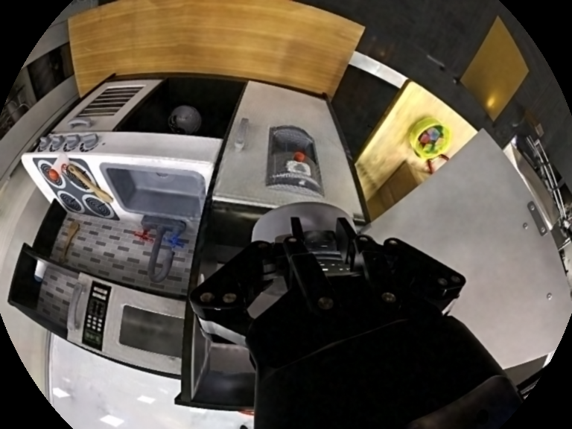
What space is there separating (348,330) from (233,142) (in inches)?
15.66

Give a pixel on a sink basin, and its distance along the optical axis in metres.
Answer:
[124, 183], 0.407 metres

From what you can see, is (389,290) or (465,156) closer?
(389,290)

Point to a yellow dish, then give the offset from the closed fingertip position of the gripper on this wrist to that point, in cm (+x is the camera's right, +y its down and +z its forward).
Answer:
(425,155), offset (37.2, -18.0, 31.5)

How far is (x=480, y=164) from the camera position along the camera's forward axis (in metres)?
0.173

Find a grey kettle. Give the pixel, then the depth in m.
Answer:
[192, 113], 0.629 m

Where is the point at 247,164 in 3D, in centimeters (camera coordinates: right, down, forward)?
(-7.0, -9.0, 36.8)

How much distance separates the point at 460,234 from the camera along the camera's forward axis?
0.191 metres

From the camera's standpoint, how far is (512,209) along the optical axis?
0.423 feet

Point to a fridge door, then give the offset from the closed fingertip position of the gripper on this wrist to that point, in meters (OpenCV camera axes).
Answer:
(257, 169), offset (-0.077, -0.093, 0.199)

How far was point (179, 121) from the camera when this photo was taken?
2.020 ft

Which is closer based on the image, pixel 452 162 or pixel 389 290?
pixel 389 290

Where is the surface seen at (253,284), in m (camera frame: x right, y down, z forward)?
(-0.019, 0.041, 0.117)

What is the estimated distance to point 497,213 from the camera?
146mm

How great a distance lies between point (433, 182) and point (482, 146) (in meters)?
0.093

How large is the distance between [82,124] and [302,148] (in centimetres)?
62.6

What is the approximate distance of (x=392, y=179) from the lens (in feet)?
1.966

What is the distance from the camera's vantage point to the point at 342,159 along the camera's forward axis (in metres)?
0.470

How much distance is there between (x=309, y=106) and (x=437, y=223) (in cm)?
52.4

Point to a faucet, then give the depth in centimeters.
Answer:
[166,265], 38.4 centimeters

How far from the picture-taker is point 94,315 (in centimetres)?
24.1

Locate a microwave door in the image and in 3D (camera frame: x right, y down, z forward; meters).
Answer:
(119, 337), at (-0.311, 0.231, 0.252)

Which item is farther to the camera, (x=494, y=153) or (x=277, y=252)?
(x=494, y=153)
